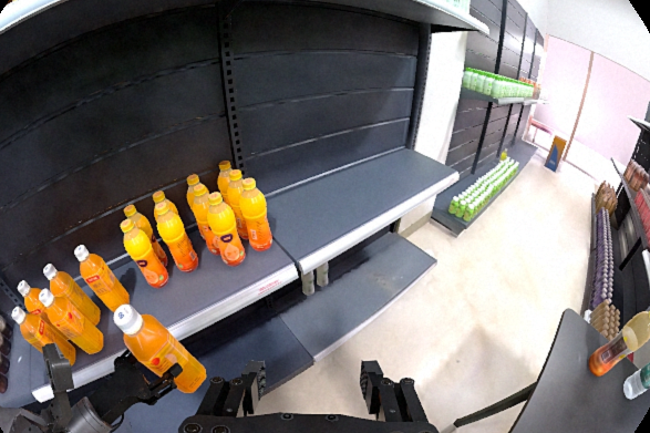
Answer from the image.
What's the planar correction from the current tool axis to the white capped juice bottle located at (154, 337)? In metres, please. Left 0.203 m, then down 0.054 m
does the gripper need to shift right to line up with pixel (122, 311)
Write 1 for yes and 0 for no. 0
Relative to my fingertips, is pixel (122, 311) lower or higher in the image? Higher
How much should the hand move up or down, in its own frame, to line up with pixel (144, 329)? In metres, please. Down 0.043 m
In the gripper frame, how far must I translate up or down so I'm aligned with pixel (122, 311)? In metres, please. Down 0.018 m
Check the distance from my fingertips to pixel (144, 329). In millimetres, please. Roughly 250 mm
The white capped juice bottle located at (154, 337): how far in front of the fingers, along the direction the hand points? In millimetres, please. Roughly 131 mm
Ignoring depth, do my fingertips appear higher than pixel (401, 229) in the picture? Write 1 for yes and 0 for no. 0
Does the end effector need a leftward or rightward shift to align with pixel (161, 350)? Left
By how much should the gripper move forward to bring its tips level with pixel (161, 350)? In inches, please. Roughly 5.4 in
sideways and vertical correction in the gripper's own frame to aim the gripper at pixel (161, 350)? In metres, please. Left 0.200 m, then down 0.075 m
